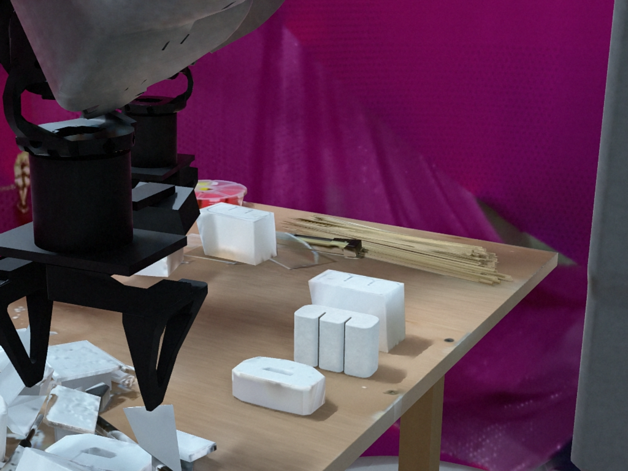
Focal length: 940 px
In this picture, how far from the camera is the white styrofoam block @ (x=313, y=327)? I need it in centimeters. 77.0
between the spot at (x=257, y=223) and the styrofoam offcut @ (x=59, y=357) which is further from camera spot at (x=257, y=223)
Please give distance of the styrofoam offcut @ (x=59, y=357) from the white styrofoam block @ (x=313, y=327). I need it in centimeters. 20.3
Between the spot at (x=492, y=271) and the spot at (x=72, y=12), what's closest to the camera? spot at (x=72, y=12)
